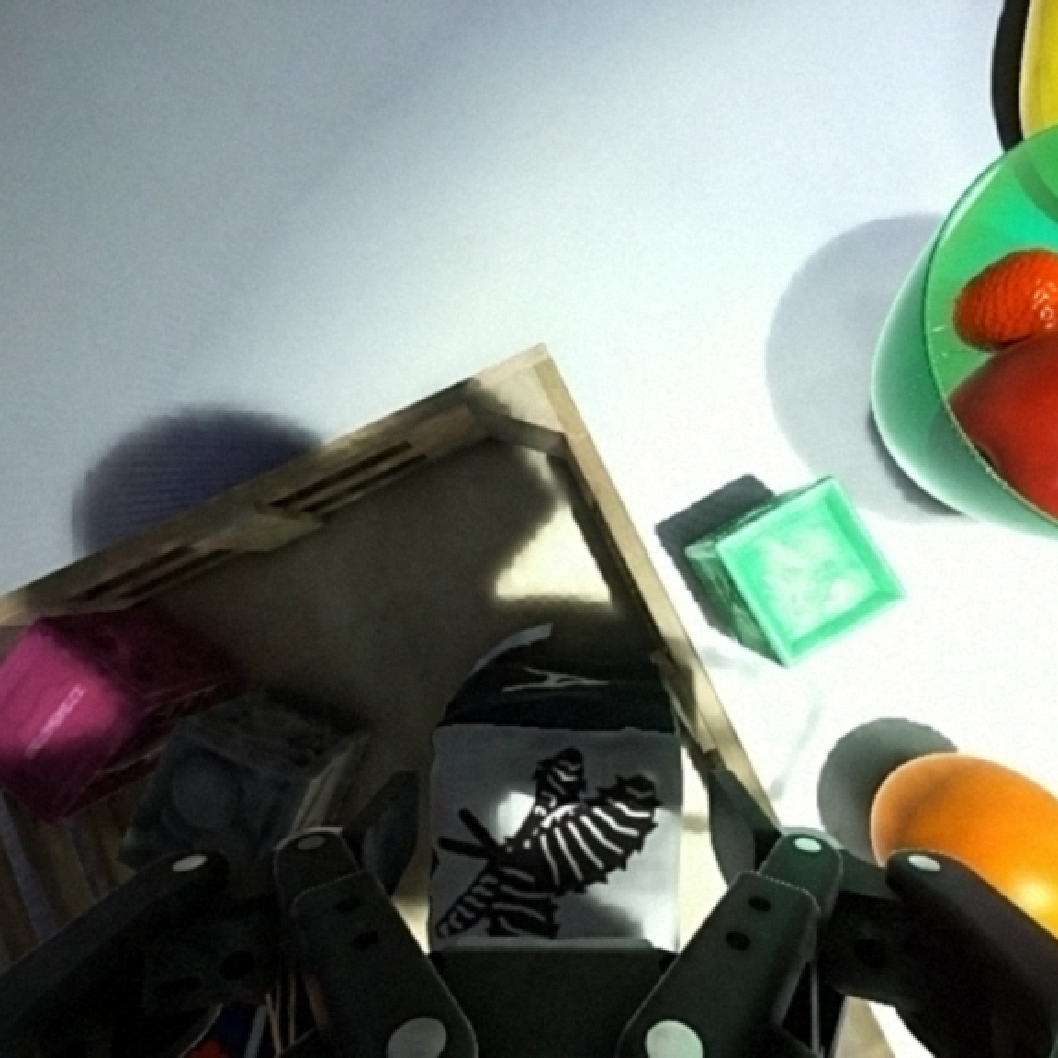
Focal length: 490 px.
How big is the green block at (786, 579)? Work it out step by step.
True size ≈ 7.3 cm
Edges: (723, 617), (868, 531)
Size in the image = sqrt((868 - 723)^2 + (617 - 531)^2) = 169 px
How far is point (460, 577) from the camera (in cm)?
23.5
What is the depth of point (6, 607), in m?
0.19
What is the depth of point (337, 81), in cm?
25.9
